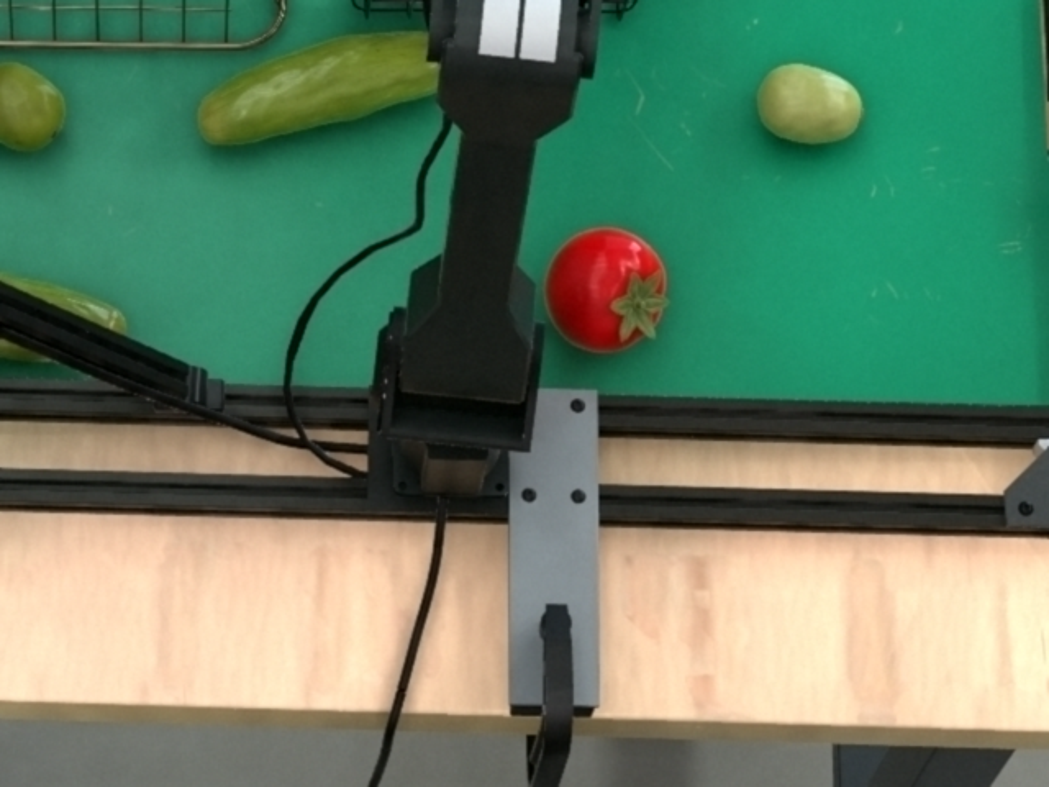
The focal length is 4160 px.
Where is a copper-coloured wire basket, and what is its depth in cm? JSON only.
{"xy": [54, 41], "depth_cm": 244.9}
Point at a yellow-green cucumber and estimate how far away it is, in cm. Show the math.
Pixel: (356, 69)
Opposite edges: (303, 47), (327, 122)
Apparent span = √((327 − 303)² + (122 − 47)²) = 79 px
Actual span ≈ 4.6 cm
Depth = focal length × actual span / apparent span = 4160 × 4.6 / 79 = 242.2 cm
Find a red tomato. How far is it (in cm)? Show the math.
Pixel: (599, 299)
Opposite edges: (593, 229), (617, 350)
Apparent span = √((617 − 593)² + (350 − 229)²) = 123 px
Actual span ≈ 7.0 cm
Depth = focal length × actual span / apparent span = 4160 × 7.0 / 123 = 236.7 cm
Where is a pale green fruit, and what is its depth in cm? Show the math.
Pixel: (815, 118)
Opposite edges: (758, 91), (860, 120)
Apparent span = √((860 − 758)² + (120 − 91)²) = 106 px
Actual span ≈ 6.2 cm
Depth = focal length × actual span / apparent span = 4160 × 6.2 / 106 = 243.3 cm
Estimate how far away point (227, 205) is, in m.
2.426
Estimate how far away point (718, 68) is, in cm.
248.4
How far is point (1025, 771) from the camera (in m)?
3.132
